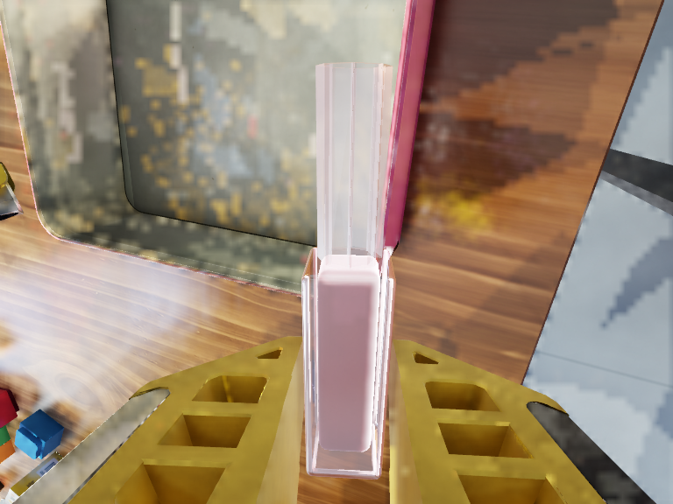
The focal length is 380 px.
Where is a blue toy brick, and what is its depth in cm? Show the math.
Pixel: (38, 437)
Edges: (21, 421), (55, 448)
Size in the image = √((55 − 21)² + (448 − 421)²) = 43 px
Actual size ≈ 4.4 cm
Depth = focal length × actual size ÷ size in the image = 380 × 4.4 ÷ 43 = 38.9 cm
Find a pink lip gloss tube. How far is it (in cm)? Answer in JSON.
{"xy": [346, 95], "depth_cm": 6.2}
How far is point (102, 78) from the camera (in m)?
0.221
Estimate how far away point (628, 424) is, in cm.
96.0
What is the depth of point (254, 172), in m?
0.218
